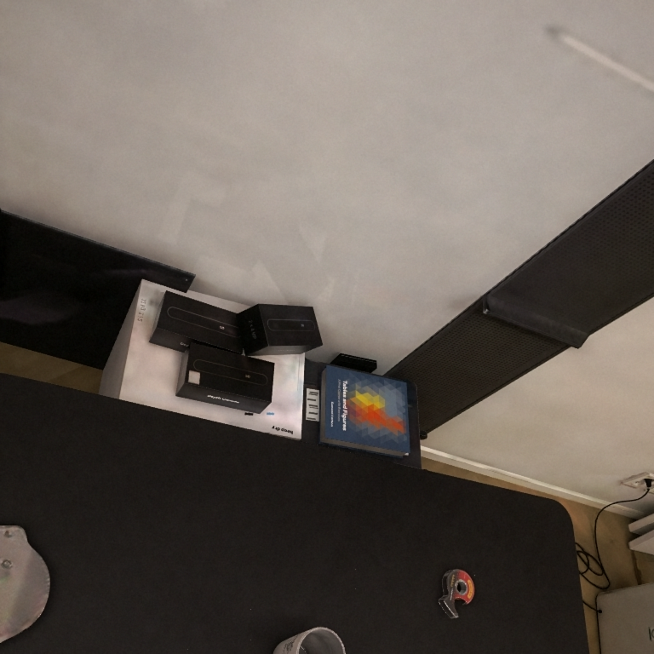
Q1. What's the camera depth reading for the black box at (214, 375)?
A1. 4.9 feet.

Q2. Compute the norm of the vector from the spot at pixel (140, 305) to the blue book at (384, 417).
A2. 2.2 feet.

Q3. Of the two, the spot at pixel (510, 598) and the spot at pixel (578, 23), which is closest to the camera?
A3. The spot at pixel (578, 23).

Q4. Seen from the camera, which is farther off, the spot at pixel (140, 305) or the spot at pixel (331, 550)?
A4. The spot at pixel (140, 305).

